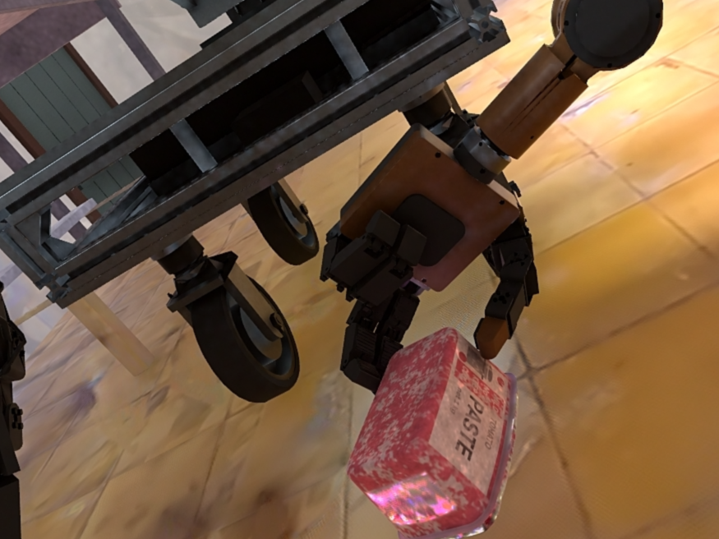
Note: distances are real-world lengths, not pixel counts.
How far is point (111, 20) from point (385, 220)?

1730 mm

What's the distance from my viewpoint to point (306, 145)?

613 mm

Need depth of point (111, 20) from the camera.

1941 mm

